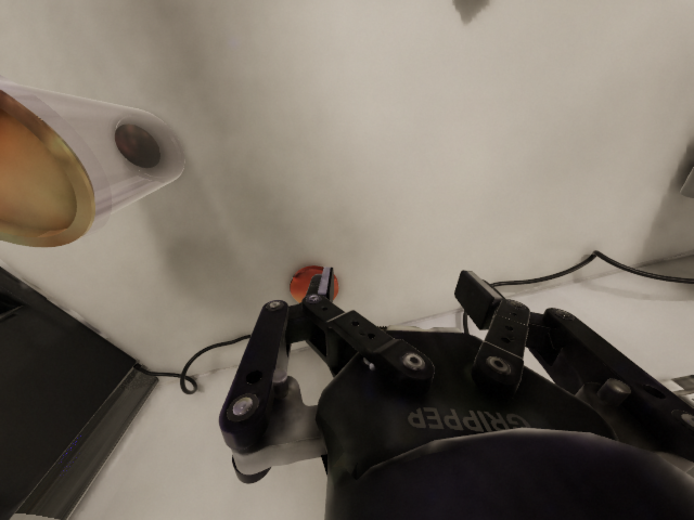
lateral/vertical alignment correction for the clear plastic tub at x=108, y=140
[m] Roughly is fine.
left by 0.20 metres, up by 0.09 metres
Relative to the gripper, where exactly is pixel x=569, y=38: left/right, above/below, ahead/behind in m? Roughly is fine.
right by 0.18 metres, up by 0.19 metres, forward by 0.14 metres
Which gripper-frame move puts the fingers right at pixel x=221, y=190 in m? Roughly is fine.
left by 0.19 metres, up by 0.05 metres, forward by 0.13 metres
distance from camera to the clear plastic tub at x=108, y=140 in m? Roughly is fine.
about 0.15 metres
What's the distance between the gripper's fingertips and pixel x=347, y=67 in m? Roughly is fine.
about 0.21 metres
